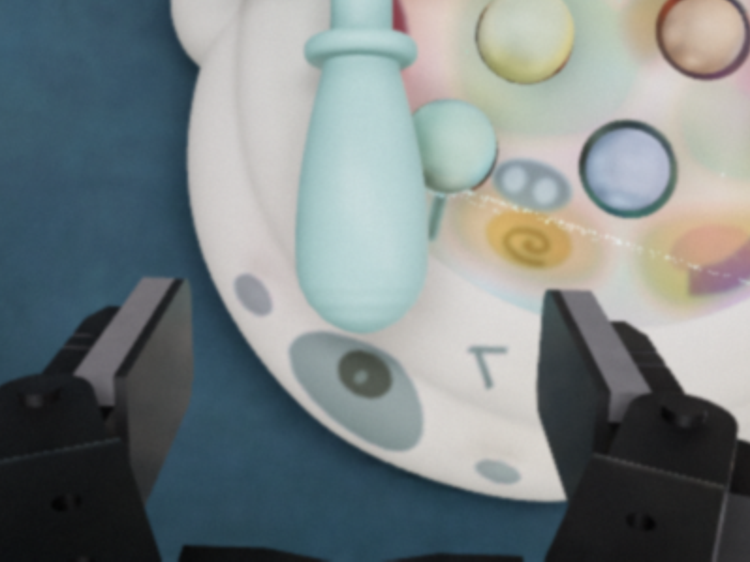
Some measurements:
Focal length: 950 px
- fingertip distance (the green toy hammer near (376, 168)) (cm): 6.2
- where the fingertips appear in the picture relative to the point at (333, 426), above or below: above
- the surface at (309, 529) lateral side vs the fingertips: left
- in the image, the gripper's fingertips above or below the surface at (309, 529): above
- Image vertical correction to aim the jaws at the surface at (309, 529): down
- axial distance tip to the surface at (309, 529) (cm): 9.6
